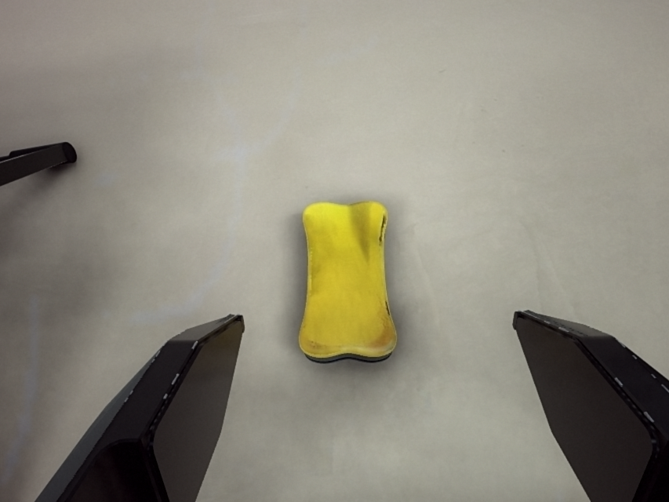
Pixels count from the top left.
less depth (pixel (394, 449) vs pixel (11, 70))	Pixel (394, 449).
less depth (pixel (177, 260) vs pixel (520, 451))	Pixel (520, 451).
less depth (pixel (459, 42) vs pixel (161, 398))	Pixel (161, 398).
